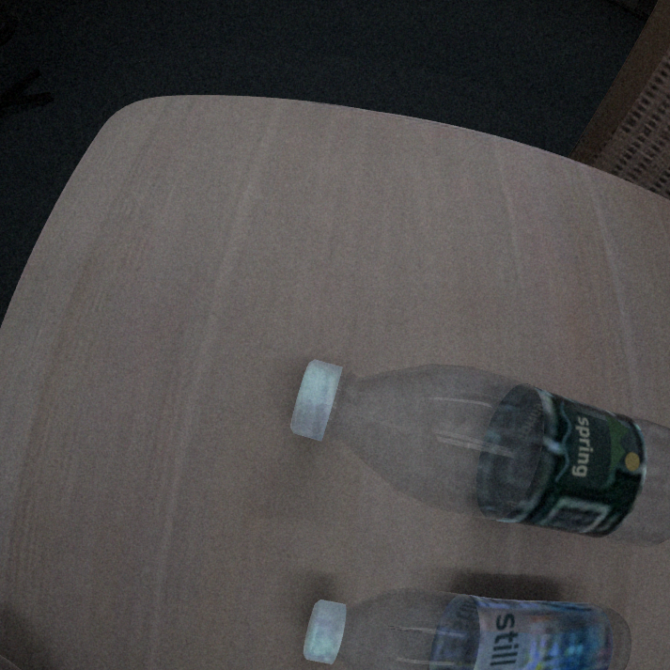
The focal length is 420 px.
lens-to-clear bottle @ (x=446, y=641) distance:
133 mm
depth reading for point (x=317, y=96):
1386 mm
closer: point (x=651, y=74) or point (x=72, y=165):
point (x=651, y=74)
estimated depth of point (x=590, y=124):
420 mm
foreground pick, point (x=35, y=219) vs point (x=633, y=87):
point (x=633, y=87)
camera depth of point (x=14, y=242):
1049 mm
